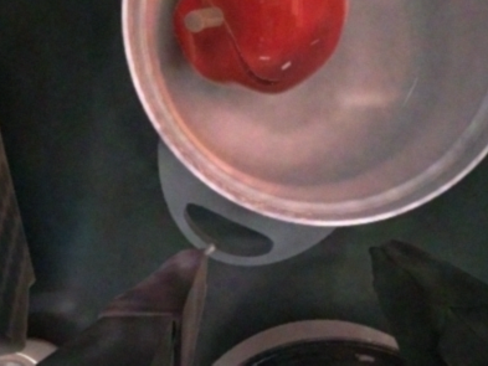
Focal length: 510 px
camera image wise should i go up or down to be aiming at the point at (199, 29)
Answer in a sentence. -> Seen from the hand camera, aiming at the point at (199, 29) calls for a shift up.
Hey, is the point at (353, 216) within 2 cm of your fingertips right now? -> Nope.
Exercise: find the lateral displacement from the fingertips to the point at (199, 29). Answer in a sentence. -> The lateral shift required before the jaws line up with the point at (199, 29) is 2.2 cm to the left.
Along the line the hand is pointing, how far ahead of the fingertips does the point at (199, 29) lie? Answer in a sentence. -> Looking down the gripper's axis, the fingertips are behind the point at (199, 29) by 4.9 cm.
